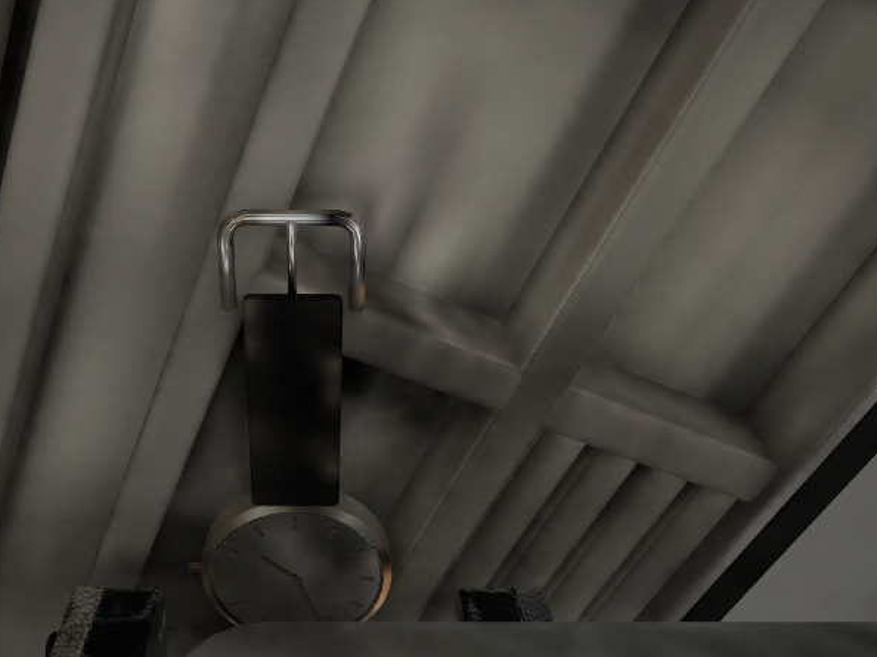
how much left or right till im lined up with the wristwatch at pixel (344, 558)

0.6 centimeters to the right

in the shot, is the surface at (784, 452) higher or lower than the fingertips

higher

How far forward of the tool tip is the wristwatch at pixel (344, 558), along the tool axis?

0.5 centimeters

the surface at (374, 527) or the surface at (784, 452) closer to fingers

the surface at (374, 527)

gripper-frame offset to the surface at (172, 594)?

2.8 centimeters to the left, 1.2 centimeters down and 1.7 centimeters forward

